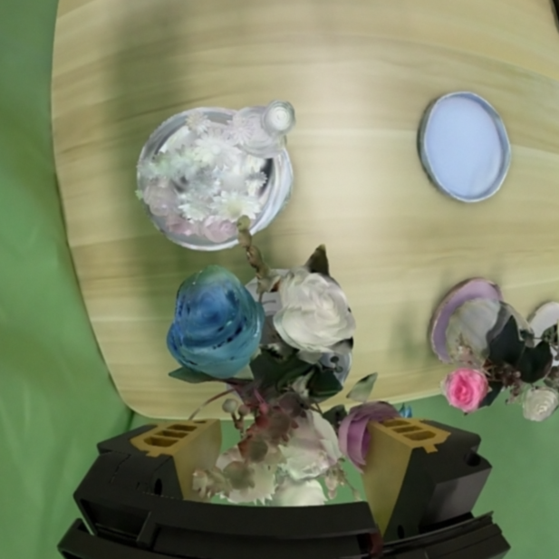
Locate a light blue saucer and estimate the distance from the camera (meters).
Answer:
(478, 164), 0.244 meters

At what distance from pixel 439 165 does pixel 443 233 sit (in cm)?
7.1

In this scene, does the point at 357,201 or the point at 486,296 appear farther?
the point at 486,296

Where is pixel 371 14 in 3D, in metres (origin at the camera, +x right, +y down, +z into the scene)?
(0.087, -0.251, 0.193)

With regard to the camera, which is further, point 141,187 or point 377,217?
point 377,217

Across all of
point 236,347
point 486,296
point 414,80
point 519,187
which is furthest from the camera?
point 486,296

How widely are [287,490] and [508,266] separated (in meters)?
0.343

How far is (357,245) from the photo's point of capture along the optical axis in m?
0.280

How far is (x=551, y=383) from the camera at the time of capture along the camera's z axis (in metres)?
0.206

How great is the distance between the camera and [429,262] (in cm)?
28.7

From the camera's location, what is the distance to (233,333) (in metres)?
0.102

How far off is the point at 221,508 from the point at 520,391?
31.0 centimetres

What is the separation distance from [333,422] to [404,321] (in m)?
0.184

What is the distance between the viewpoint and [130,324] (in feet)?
1.020

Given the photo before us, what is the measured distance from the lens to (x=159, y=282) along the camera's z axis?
11.48 inches

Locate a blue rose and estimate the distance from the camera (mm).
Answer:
[227, 337], 101 mm

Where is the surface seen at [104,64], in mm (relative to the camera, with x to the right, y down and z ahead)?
(-174, -214, 205)

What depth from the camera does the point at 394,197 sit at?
0.262 meters

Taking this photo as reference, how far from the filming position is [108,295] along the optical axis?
29.7 cm

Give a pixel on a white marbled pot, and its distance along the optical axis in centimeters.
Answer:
(302, 344), 12.8 centimeters
